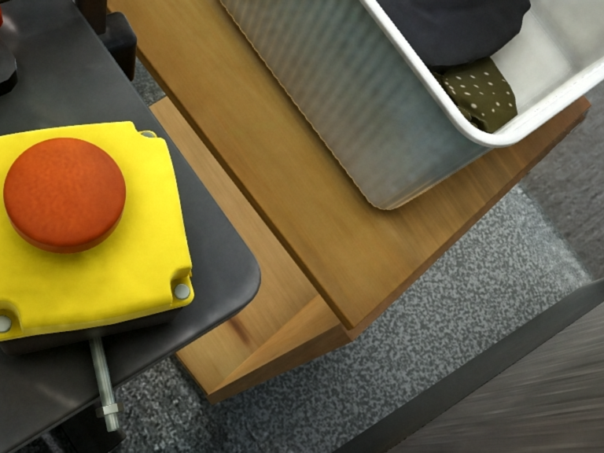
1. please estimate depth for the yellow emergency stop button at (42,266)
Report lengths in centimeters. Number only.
26.1
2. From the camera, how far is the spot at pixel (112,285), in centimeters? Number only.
26.7
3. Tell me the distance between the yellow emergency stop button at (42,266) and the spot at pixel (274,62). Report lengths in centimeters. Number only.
33.3
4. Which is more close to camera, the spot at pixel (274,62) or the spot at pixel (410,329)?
spot at pixel (274,62)
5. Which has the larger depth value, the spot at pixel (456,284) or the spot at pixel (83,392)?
spot at pixel (456,284)
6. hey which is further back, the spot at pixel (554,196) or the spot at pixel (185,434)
spot at pixel (554,196)
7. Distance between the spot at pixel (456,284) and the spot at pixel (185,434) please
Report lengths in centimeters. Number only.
55.1
